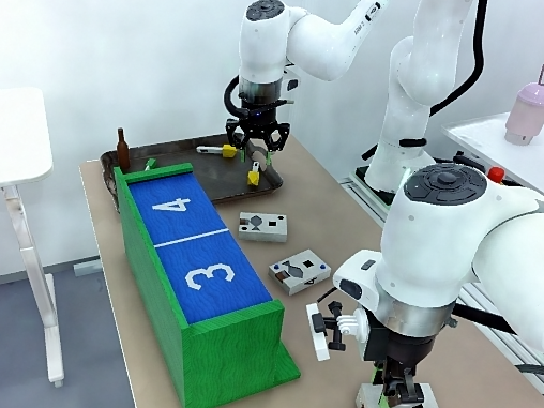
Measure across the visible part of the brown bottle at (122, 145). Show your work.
Real size ~ 10.7 cm
Opposite edges: (120, 127), (125, 169)
Size in the image = sqrt((125 - 120)**2 + (169 - 127)**2) = 42 px
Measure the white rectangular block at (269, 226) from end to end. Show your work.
Real size ~ 9.9 cm
Opposite edges: (239, 225), (286, 228)
Size in the image = sqrt((286 - 239)**2 + (228 - 225)**2) = 47 px
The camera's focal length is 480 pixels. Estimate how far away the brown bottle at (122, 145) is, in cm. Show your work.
Depth = focal length * real size / size in the image = 480 * 10.7 / 42 = 122.3 cm
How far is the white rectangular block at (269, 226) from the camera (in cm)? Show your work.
Depth = focal length * real size / size in the image = 480 * 9.9 / 47 = 101.1 cm
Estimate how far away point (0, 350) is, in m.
1.857
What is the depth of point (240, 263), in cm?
71.4
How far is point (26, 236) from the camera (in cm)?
157.5
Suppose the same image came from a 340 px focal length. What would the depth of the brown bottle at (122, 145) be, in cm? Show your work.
Depth = focal length * real size / size in the image = 340 * 10.7 / 42 = 86.6 cm
